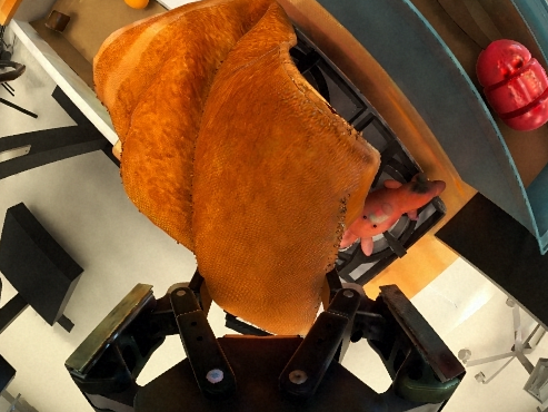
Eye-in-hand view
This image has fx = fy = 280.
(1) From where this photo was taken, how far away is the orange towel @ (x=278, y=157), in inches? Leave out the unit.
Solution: 3.8
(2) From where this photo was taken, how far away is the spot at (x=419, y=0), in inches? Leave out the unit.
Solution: 4.8
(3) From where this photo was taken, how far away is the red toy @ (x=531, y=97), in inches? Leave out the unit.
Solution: 3.8
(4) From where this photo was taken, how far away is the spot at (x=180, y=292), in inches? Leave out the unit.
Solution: 4.8
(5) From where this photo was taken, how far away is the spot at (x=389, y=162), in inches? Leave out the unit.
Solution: 9.8
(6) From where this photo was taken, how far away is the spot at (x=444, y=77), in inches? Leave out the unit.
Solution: 4.9
